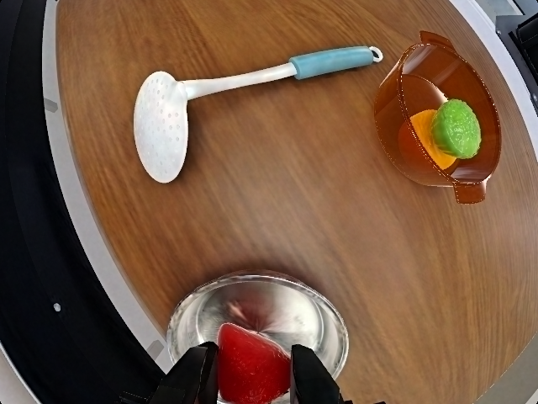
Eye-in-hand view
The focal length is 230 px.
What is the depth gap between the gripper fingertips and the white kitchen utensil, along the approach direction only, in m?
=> 0.007 m
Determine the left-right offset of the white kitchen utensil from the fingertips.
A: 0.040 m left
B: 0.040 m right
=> A: 0.040 m left
